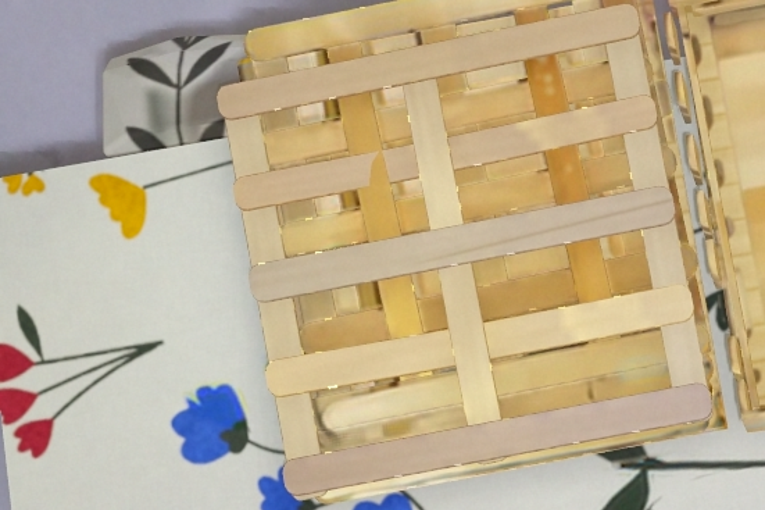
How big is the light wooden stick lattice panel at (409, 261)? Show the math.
Physical size ≈ 11.4 cm
Endpoints: (251, 293), (674, 210)
Size in the image = √((674 - 251)² + (293 - 210)²) = 431 px
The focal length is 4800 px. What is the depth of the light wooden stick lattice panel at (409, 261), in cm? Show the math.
Distance = focal length · physical size / size in the image = 4800 · 11.4 / 431 = 127.0 cm
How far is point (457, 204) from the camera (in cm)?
126.5
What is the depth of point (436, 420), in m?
1.261
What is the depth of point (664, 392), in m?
1.253
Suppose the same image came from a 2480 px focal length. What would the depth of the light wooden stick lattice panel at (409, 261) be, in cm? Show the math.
Distance = focal length · physical size / size in the image = 2480 · 11.4 / 431 = 65.6 cm
